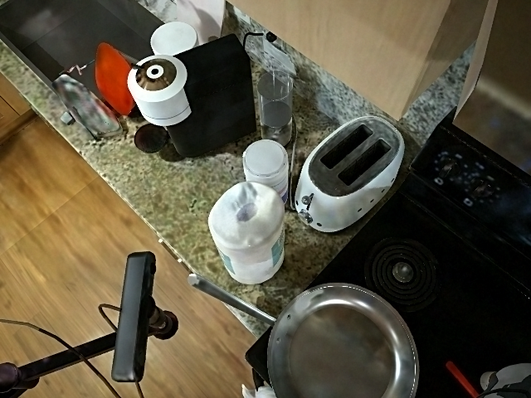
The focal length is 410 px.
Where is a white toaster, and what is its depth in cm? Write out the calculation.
Pixel: (328, 181)
Edge pixels: (301, 220), (394, 126)
Apparent size = sqrt((394 - 301)**2 + (220 - 126)**2) = 132 px
Real size ~ 31.7 cm
Distance = focal length * real size / apparent size = 410 * 31.7 / 132 = 98.5 cm
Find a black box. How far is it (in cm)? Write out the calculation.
Pixel: (206, 77)
Edge pixels: (142, 115), (253, 84)
Apparent size = sqrt((253 - 142)**2 + (115 - 84)**2) = 115 px
Real size ~ 27.9 cm
Distance = focal length * real size / apparent size = 410 * 27.9 / 115 = 99.5 cm
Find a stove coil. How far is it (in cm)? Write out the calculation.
Pixel: (402, 275)
Edge pixels: (376, 257), (430, 293)
Apparent size = sqrt((430 - 376)**2 + (293 - 257)**2) = 65 px
Real size ~ 14.4 cm
Distance = focal length * real size / apparent size = 410 * 14.4 / 65 = 90.8 cm
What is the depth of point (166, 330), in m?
0.656
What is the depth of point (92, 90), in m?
1.525
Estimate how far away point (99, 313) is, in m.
1.868
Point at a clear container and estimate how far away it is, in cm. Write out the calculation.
Pixel: (279, 119)
Edge pixels: (259, 120), (291, 118)
Apparent size = sqrt((291 - 259)**2 + (120 - 118)**2) = 32 px
Real size ~ 8.5 cm
Distance = focal length * real size / apparent size = 410 * 8.5 / 32 = 108.9 cm
